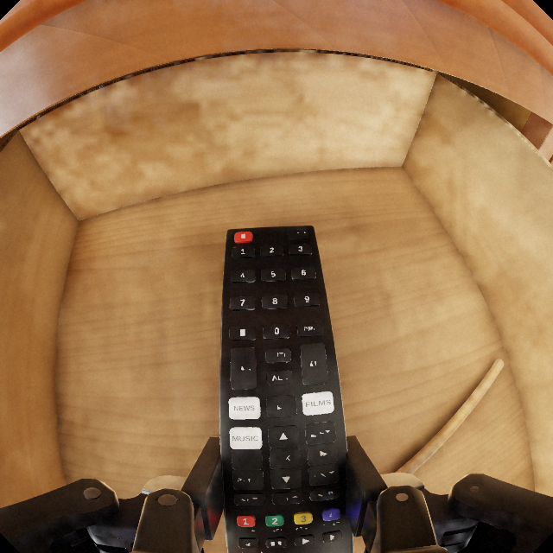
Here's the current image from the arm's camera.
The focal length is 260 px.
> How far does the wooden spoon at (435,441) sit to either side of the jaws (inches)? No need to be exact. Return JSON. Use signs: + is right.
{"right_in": 3}
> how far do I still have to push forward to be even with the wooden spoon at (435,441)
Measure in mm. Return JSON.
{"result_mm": 24}
